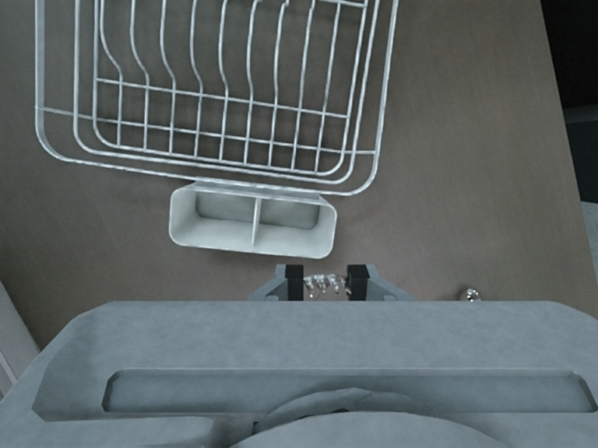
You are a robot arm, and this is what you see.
Q1. pointing at the white wire dish rack located at (40,43): required horizontal and vertical move
A1. 8.9 inches left; 4.9 inches up

Q2. find the forward offset of the white wire dish rack located at (40,43) from the fingertips along the tool axis
A2. 6.0 inches

